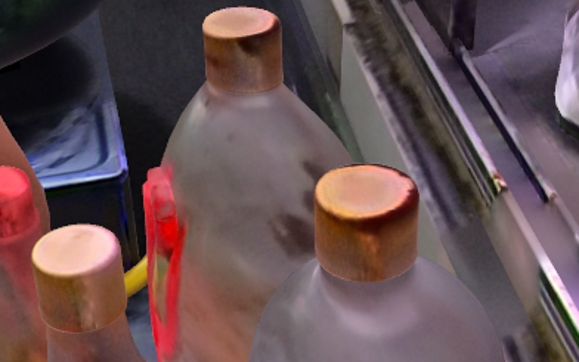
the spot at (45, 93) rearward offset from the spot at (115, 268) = 41 cm
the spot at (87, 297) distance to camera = 40 cm
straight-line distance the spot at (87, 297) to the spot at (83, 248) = 2 cm
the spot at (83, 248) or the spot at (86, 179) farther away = The spot at (86, 179)
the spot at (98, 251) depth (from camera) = 40 cm
